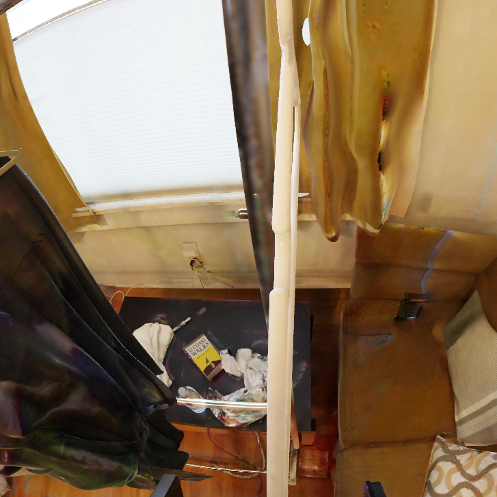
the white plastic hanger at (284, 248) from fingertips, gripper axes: right by 0.6 centimetres, then up by 10.7 centimetres, then forward by 0.7 centimetres
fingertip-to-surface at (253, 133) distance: 18.8 centimetres
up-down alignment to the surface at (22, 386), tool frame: down by 6.2 centimetres
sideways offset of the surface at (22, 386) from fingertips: left by 37.0 centimetres
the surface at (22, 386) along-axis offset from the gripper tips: 18.3 centimetres
